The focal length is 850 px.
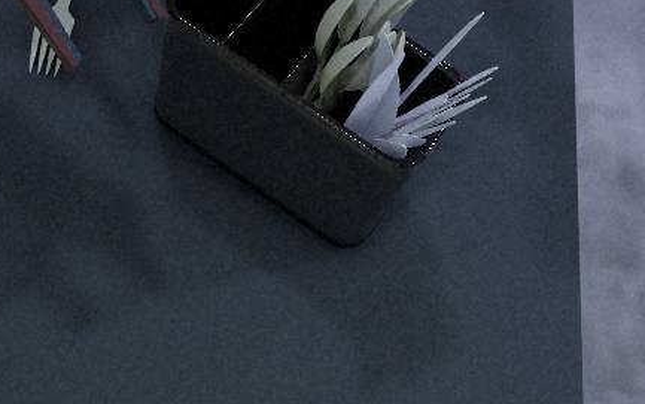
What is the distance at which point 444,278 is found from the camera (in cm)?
61.6

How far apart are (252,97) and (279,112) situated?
0.02 meters

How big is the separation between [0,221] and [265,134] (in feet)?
0.61

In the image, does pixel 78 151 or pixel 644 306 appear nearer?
pixel 78 151

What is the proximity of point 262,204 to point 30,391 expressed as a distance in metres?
0.20

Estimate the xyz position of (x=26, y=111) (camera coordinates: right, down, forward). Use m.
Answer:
(-0.211, -0.064, 0.593)

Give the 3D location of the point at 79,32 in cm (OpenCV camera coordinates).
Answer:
(-18.3, -12.8, 63.0)

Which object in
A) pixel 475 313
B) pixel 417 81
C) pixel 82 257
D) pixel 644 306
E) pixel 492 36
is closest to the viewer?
pixel 417 81

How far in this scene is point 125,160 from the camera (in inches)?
23.44

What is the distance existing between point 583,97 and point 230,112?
148.4 centimetres

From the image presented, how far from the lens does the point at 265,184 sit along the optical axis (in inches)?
23.23

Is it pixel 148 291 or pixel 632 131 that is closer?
pixel 148 291

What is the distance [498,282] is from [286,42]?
22.8 cm

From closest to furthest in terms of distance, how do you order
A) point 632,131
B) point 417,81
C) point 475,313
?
point 417,81
point 475,313
point 632,131

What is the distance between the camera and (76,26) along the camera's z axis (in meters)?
0.63

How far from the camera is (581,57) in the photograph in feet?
6.33

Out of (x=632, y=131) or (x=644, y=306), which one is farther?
(x=632, y=131)

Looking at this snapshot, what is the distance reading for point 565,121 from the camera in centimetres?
69.9

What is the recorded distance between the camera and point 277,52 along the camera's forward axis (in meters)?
0.61

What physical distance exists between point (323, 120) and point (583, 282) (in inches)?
51.66

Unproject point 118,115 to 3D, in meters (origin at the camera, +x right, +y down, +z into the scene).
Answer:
(-0.148, -0.062, 0.608)

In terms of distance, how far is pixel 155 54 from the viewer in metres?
0.64

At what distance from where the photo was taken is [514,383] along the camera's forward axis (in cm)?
59.5
